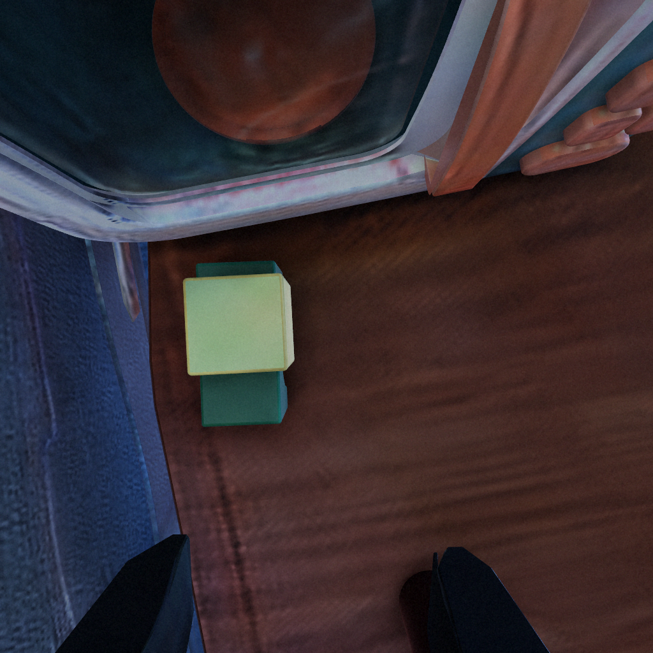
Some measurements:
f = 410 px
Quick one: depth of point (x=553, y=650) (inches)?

roughly 7.1in

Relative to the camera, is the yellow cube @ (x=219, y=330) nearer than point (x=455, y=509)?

yes

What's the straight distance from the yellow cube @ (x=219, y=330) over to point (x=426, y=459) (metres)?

roughly 0.113m

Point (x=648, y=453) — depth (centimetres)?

roughly 18.2cm

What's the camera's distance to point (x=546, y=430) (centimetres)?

roughly 18.1cm

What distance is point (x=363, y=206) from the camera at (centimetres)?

roughly 18.1cm

